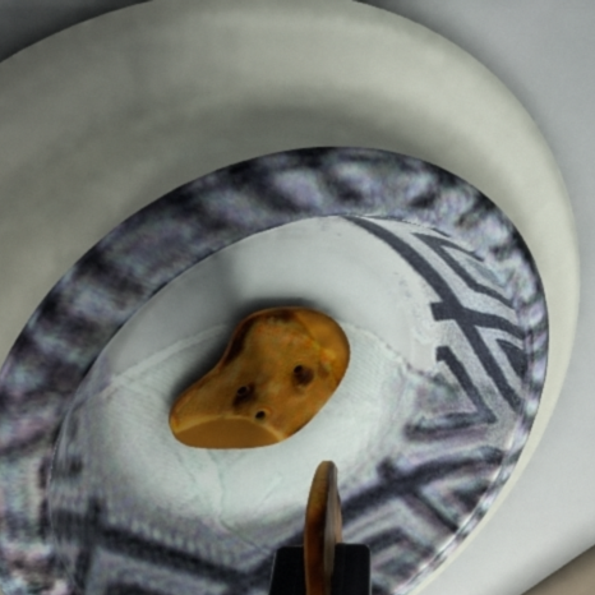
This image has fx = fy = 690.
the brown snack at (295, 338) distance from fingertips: 7 cm
